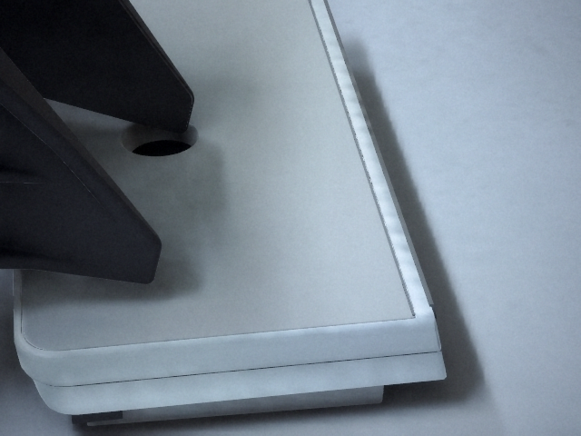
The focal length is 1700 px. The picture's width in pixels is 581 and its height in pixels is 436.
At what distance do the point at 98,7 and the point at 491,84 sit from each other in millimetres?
145

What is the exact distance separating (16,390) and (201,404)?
0.047 meters

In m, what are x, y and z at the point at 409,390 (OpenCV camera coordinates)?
(0.029, 0.042, 0.417)

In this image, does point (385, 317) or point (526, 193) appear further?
point (526, 193)

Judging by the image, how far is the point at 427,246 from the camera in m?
0.465

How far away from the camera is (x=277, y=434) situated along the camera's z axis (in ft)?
1.325

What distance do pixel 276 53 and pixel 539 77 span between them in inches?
3.58

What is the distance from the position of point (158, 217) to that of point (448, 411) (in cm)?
8.9

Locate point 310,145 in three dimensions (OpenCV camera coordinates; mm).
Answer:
(5, -20, 461)

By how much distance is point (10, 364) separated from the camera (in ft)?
1.394

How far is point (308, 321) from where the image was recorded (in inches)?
15.70

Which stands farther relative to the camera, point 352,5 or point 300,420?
point 352,5

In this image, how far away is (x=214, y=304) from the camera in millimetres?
404

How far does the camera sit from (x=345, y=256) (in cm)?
42.0

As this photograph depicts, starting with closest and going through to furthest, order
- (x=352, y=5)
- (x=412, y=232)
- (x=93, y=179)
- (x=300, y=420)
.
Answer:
(x=93, y=179) → (x=300, y=420) → (x=412, y=232) → (x=352, y=5)

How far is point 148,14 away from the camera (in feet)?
1.714

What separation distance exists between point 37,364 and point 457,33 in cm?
22.8

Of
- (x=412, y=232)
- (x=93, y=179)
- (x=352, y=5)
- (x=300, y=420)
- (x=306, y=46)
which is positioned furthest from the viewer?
(x=352, y=5)

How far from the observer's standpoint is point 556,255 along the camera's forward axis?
46.2cm

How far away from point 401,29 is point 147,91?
13.4 cm

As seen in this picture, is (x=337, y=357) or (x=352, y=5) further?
(x=352, y=5)

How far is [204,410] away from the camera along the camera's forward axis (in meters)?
0.407

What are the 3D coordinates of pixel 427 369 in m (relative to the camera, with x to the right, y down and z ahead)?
(0.032, 0.036, 0.403)
